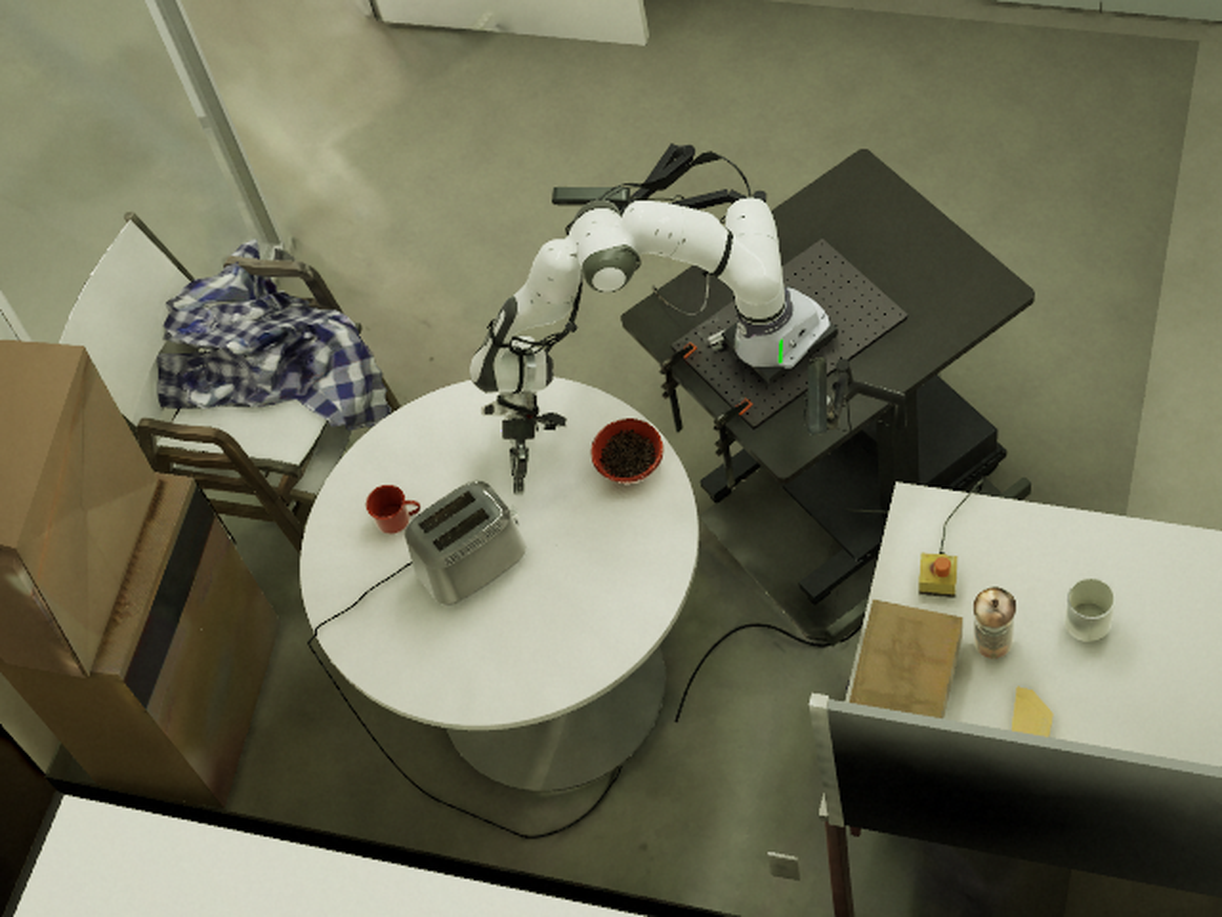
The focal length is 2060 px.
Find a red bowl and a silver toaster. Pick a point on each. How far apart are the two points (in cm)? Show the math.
Red bowl: at (655, 438), depth ≈ 471.4 cm
Silver toaster: at (457, 533), depth ≈ 453.5 cm
Gap in the image plane ≈ 48.9 cm
Depth gap = 471.4 - 453.5 = 17.9 cm
Total distance = sqrt(gap in the image plane^2 + depth gap^2) = sqrt(48.9^2 + 17.9^2) = 52.1 cm
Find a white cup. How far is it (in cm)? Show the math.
Position in the image: (1095, 593)
Edge pixels: (1084, 641), (1095, 577)
Size in the image = sqrt((1095 - 1084)^2 + (641 - 577)^2) = 65 px
True size ≈ 13.9 cm
Distance = focal length * true size / size in the image = 2060 * 13.9 / 65 = 440.5 cm
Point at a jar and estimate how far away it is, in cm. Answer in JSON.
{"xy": [999, 640], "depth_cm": 429.9}
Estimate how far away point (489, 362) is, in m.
4.501
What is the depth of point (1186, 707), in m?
4.256
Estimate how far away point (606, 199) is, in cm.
447.2
